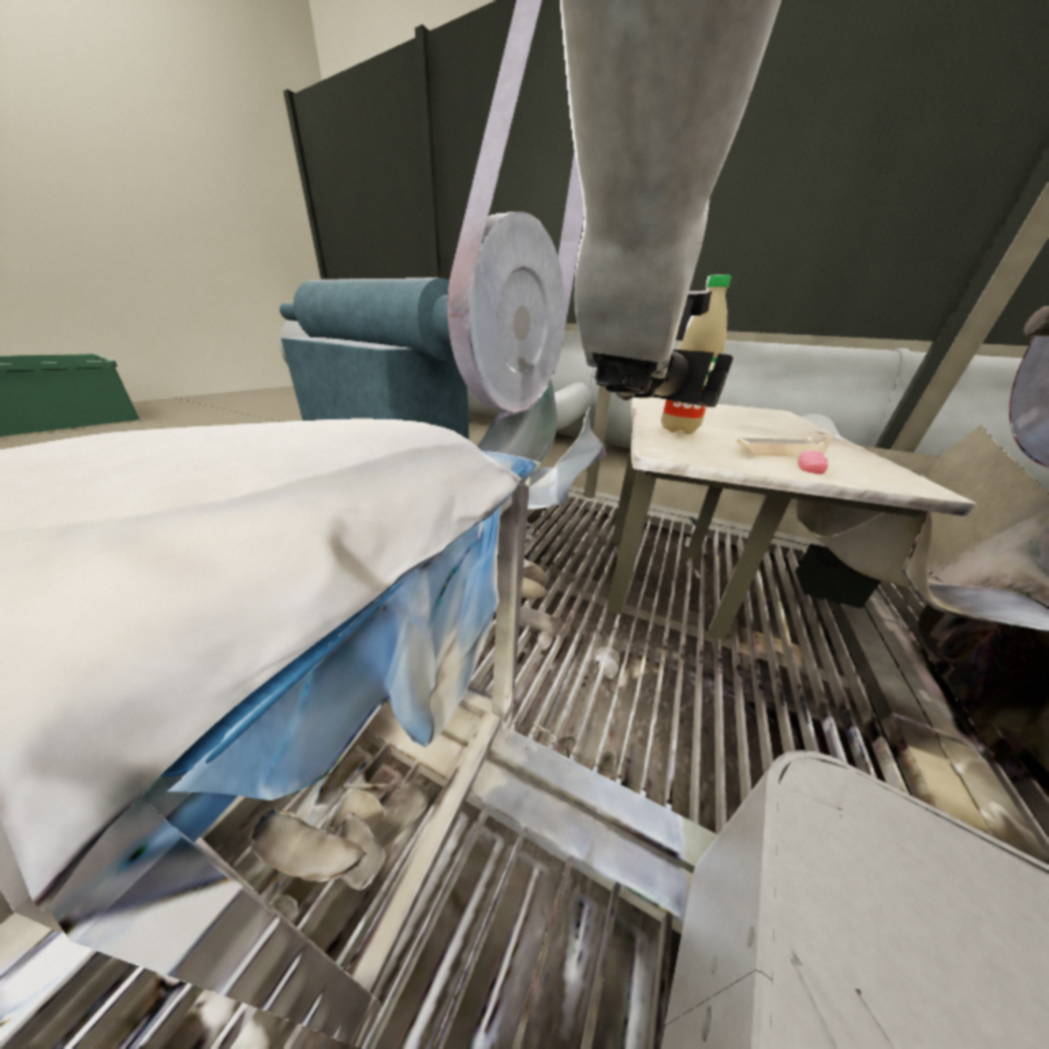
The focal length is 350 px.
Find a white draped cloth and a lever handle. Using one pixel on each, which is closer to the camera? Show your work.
White draped cloth: at (94, 674), depth ≈ 10.7 cm
Lever handle: at (756, 445), depth ≈ 49.0 cm
Comparison: 10.7 < 49.0
Closer to the camera: white draped cloth
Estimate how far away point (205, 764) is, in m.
0.12
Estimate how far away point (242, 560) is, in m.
0.15
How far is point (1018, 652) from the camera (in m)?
0.53
